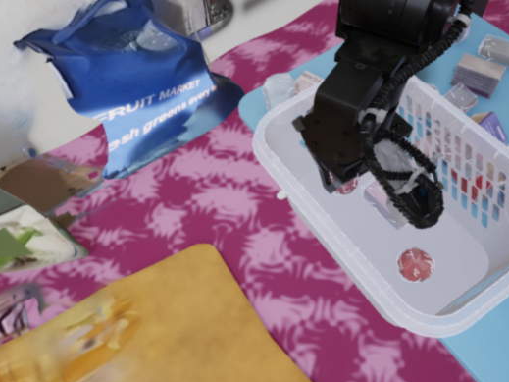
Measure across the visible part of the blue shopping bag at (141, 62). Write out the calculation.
Actual span ≈ 24.5 cm
Edge pixels: (69, 105), (185, 37)
Span in the image = √((185 − 69)² + (105 − 37)²) = 134 px
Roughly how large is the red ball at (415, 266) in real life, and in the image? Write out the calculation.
Actual span ≈ 4.0 cm
Edge pixels: (415, 246), (415, 283)
Span in the image = 283 − 246 = 37 px
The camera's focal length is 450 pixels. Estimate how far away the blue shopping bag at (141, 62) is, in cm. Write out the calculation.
Depth = focal length × actual span / span in the image = 450 × 24.5 / 134 = 82.3 cm
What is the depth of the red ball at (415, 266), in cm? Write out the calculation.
Depth = focal length × actual span / span in the image = 450 × 4.0 / 37 = 48.6 cm
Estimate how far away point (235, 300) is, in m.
0.762
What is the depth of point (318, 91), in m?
0.352
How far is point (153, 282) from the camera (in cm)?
79.5
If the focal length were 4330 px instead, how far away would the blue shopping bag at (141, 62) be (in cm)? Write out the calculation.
Depth = focal length × actual span / span in the image = 4330 × 24.5 / 134 = 791.7 cm
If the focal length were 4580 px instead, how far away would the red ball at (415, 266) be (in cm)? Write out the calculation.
Depth = focal length × actual span / span in the image = 4580 × 4.0 / 37 = 495.1 cm
